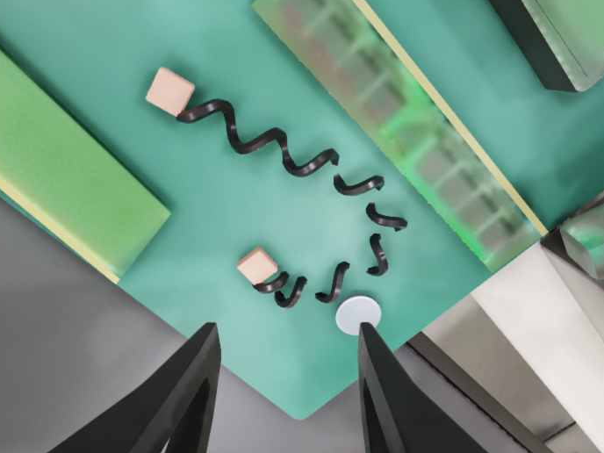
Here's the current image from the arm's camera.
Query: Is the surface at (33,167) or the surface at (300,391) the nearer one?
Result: The surface at (33,167)
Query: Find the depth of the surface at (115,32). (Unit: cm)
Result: Roughly 13.7 centimeters
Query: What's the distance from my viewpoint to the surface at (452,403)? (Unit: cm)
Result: Roughly 22.2 centimeters
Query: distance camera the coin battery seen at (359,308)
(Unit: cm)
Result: Roughly 17.9 centimeters
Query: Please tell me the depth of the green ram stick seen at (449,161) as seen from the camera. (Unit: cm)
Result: Roughly 15.7 centimeters
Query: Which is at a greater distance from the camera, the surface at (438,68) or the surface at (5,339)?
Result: The surface at (5,339)
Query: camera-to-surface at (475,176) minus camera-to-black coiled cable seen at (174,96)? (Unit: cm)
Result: Roughly 2.1 centimeters
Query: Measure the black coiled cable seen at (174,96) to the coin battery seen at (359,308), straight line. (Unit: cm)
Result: Roughly 11.0 centimeters
